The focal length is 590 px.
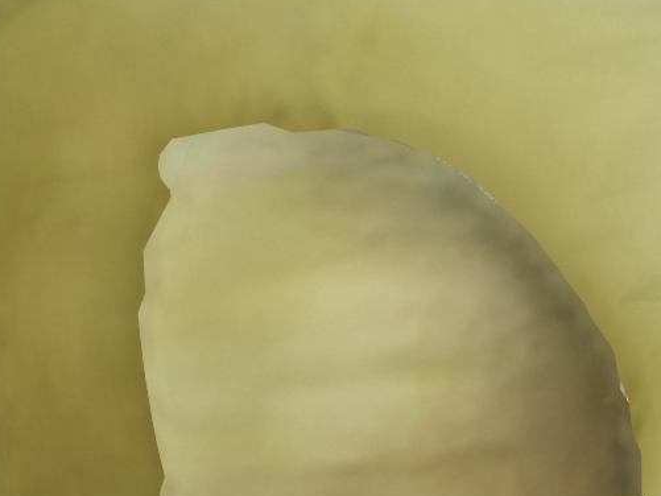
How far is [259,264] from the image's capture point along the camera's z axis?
0.113m

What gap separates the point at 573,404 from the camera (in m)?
0.108

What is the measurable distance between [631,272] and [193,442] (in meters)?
0.104

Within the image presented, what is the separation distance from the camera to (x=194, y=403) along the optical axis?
11.6cm

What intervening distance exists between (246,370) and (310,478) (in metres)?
0.026

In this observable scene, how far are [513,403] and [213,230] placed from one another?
2.71 inches

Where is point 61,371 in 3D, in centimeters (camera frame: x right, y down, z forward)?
(-7.1, 3.0, 13.9)

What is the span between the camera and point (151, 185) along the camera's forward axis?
0.138 meters

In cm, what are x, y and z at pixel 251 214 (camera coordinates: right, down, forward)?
(-1.5, -0.7, 11.3)

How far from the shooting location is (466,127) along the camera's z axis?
120 millimetres

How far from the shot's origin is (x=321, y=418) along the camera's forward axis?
112 millimetres

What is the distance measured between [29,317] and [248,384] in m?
0.064

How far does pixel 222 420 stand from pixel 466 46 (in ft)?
0.303

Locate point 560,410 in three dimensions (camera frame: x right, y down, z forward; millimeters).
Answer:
(46, 33, 108)

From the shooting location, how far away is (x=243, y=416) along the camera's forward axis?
11.5 cm

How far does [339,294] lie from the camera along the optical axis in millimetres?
111

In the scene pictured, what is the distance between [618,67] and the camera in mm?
110

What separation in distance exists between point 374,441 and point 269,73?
84 millimetres
